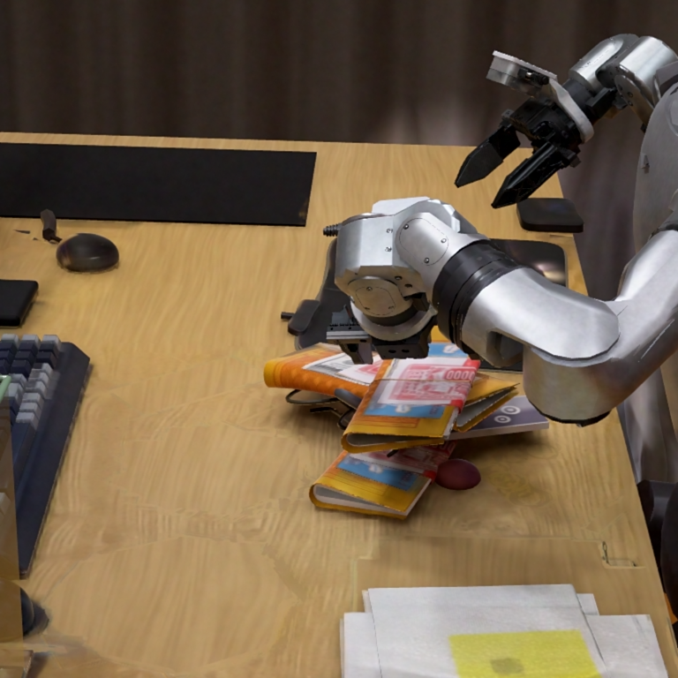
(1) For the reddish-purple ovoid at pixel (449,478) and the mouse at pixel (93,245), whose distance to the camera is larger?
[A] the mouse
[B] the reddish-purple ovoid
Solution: [A]
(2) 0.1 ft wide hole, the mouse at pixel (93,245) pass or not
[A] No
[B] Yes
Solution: [A]
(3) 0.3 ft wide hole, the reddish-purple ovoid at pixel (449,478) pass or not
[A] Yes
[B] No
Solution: [A]
